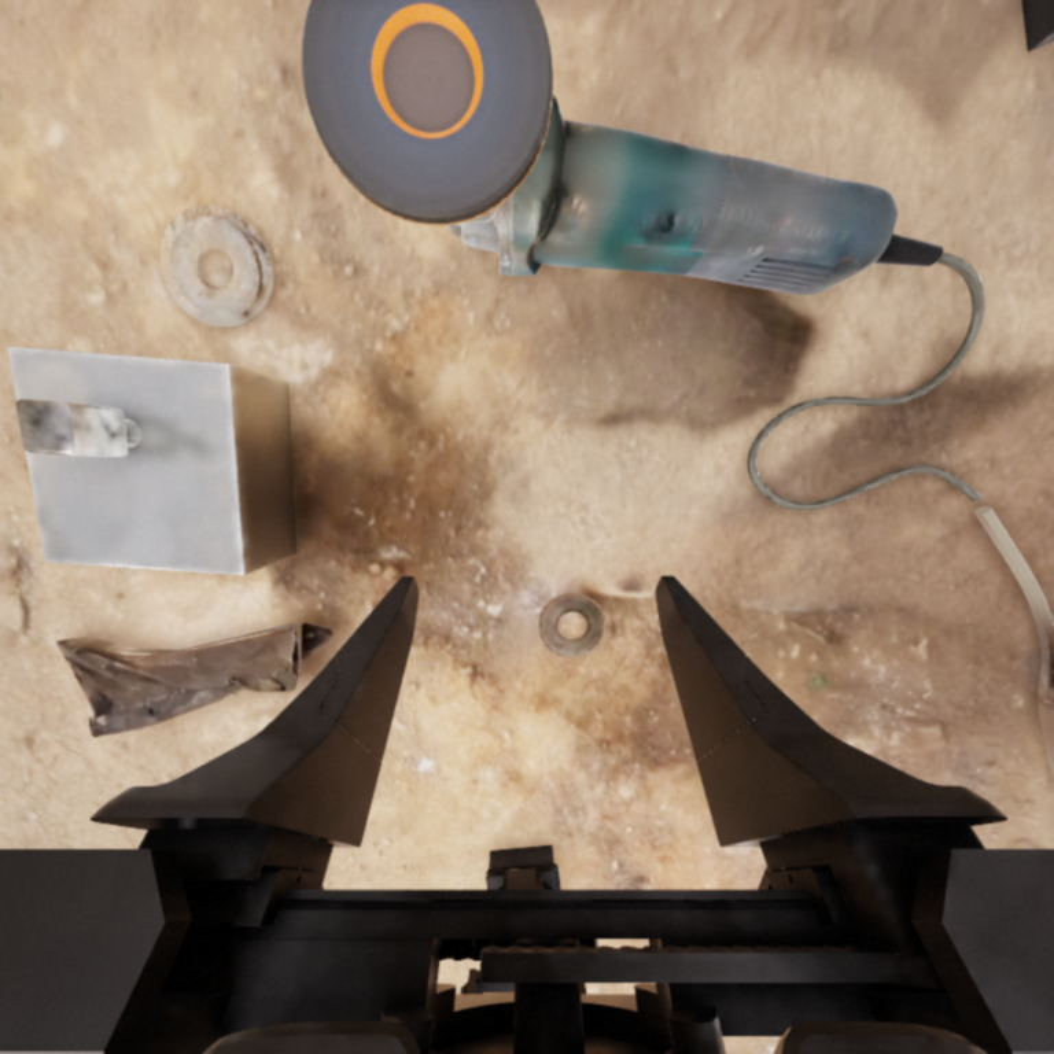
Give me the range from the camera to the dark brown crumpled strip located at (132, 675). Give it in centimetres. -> ~29.7 cm
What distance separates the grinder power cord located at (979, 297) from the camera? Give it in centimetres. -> ~24.7 cm
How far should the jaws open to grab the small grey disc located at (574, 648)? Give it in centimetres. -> ~5.5 cm
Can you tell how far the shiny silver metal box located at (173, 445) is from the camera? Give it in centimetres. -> ~22.4 cm
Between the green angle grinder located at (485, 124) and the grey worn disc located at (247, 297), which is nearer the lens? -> the green angle grinder
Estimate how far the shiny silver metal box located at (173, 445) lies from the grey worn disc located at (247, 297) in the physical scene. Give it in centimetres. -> ~12.0 cm
